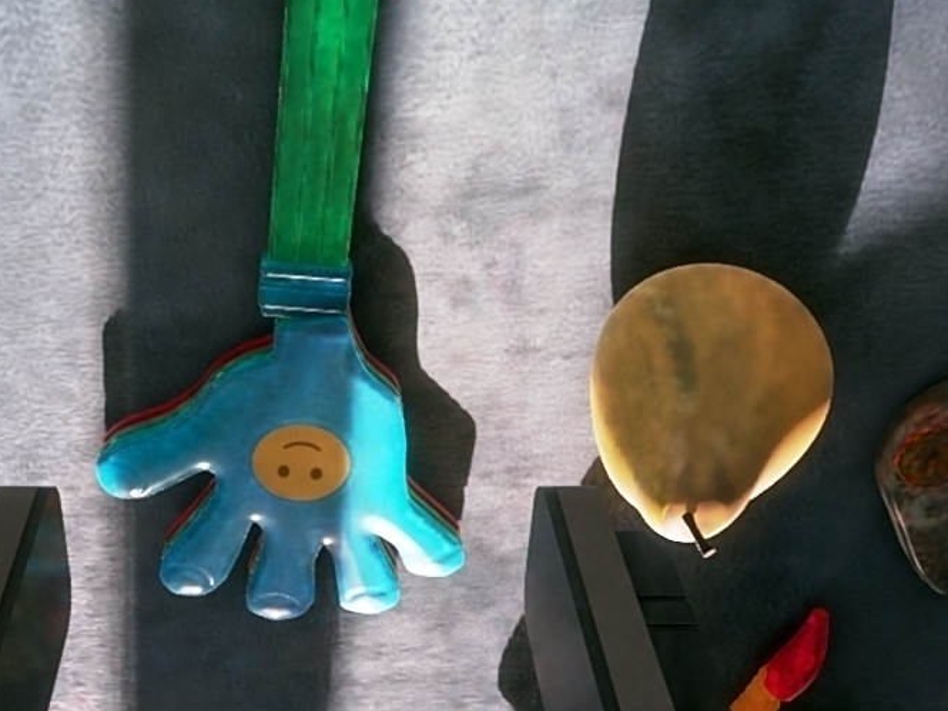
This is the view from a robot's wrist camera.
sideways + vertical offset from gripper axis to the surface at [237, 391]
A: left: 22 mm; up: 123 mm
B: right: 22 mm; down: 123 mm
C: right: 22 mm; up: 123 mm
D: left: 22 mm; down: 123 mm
D: left: 22 mm; down: 123 mm

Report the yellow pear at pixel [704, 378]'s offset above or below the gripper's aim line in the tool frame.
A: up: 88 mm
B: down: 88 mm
B: down: 88 mm

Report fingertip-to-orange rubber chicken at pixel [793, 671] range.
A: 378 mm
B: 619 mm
A: 378 mm

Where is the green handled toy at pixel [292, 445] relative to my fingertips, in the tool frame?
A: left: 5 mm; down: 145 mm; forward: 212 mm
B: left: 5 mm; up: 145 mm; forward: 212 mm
A: left: 5 mm; down: 145 mm; forward: 212 mm

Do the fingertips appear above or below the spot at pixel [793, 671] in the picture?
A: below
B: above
B: above

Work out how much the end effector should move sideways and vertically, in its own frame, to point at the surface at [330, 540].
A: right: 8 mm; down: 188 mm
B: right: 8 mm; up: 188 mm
A: right: 8 mm; down: 188 mm

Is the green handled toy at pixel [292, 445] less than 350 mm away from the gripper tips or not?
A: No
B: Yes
B: Yes

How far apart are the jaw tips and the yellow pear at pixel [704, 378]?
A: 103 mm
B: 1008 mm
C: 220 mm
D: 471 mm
C: 220 mm

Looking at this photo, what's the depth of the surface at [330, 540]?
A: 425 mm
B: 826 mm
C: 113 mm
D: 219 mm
A: 425 mm

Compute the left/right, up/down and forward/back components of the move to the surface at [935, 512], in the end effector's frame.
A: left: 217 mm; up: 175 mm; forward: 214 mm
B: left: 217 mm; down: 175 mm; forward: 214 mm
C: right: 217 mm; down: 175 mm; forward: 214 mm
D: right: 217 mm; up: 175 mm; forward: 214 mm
C: right: 217 mm; down: 175 mm; forward: 214 mm

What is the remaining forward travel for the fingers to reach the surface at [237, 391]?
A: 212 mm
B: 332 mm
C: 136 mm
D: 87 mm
A: 212 mm

